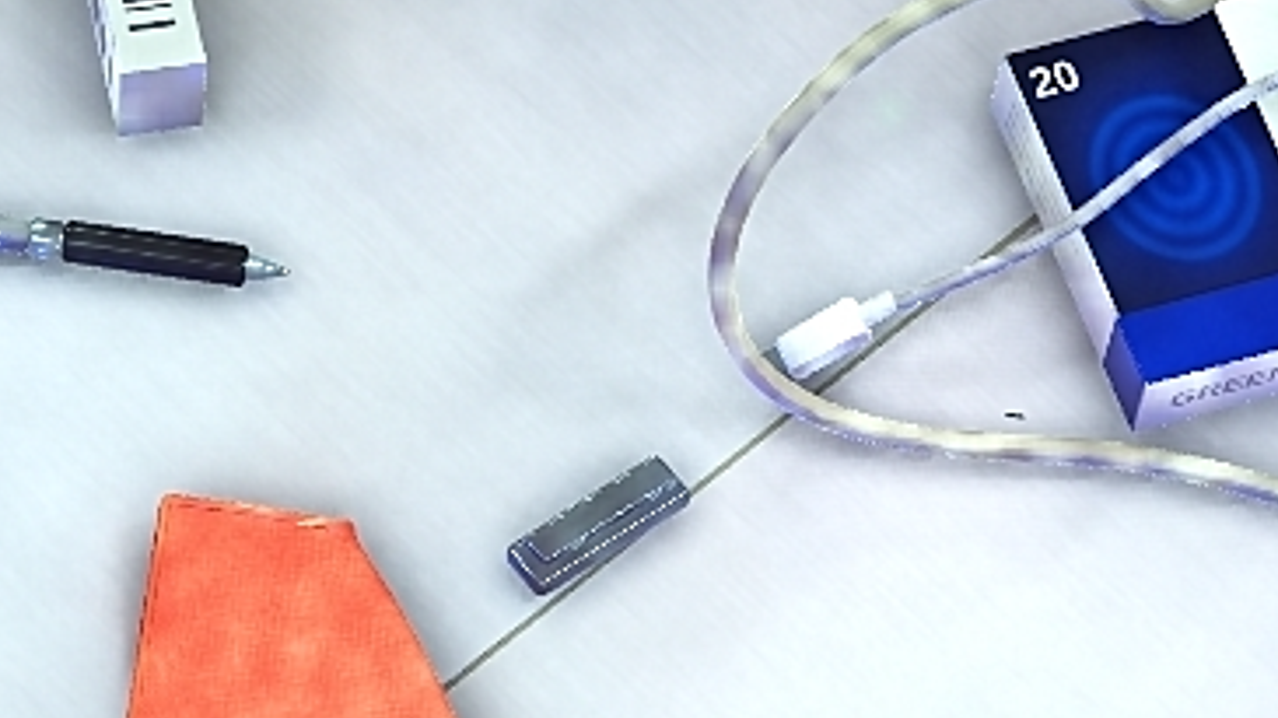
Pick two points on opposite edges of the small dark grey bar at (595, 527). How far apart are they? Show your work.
Actual size ≈ 4.3 cm
Edges: (518, 576), (676, 476)
Size in the image = √((676 - 518)² + (576 - 476)²) = 187 px
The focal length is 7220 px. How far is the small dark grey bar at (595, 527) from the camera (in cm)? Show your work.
Depth = focal length · actual size / size in the image = 7220 · 4.3 / 187 = 166.0 cm
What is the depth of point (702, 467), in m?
1.65
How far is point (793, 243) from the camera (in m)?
1.68
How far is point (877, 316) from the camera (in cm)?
165.2
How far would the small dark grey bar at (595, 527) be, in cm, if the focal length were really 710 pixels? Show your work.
Depth = focal length · actual size / size in the image = 710 · 4.3 / 187 = 16.3 cm
